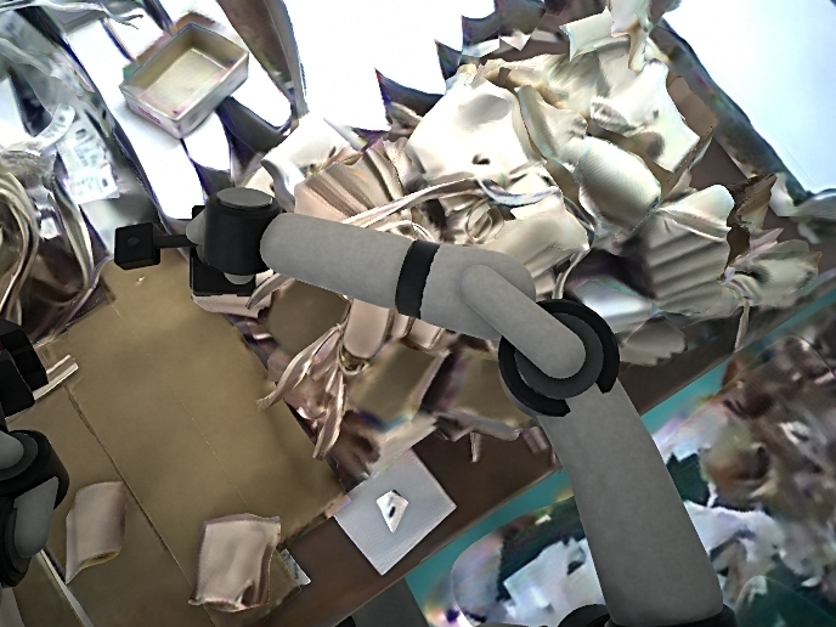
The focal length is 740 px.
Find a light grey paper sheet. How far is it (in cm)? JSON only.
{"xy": [365, 515], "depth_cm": 89.8}
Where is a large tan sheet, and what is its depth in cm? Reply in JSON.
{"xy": [162, 453], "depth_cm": 86.4}
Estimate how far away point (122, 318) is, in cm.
91.3
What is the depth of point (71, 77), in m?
0.924
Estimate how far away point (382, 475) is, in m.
0.920
